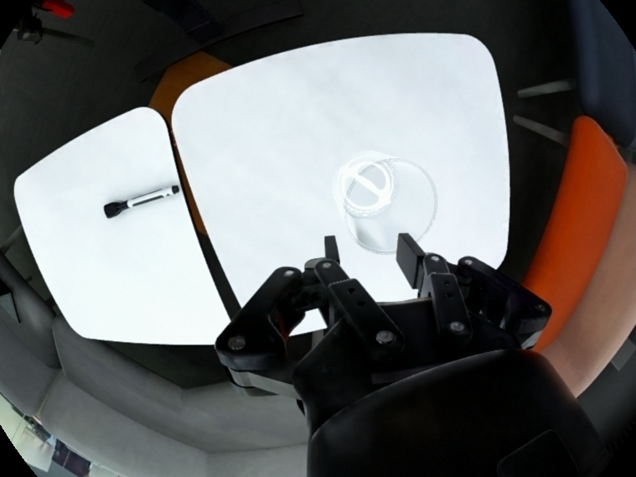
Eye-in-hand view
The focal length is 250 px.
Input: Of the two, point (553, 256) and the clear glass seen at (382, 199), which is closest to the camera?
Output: The nearer one is the clear glass seen at (382, 199).
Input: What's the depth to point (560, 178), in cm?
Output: About 95.7 cm.
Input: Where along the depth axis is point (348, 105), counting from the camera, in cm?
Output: 23.8 cm, roughly.
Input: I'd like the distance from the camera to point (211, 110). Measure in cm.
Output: Its depth is about 22.8 cm.
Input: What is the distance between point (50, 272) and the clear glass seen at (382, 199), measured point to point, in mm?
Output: My estimate is 592 mm.
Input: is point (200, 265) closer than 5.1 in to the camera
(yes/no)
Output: no
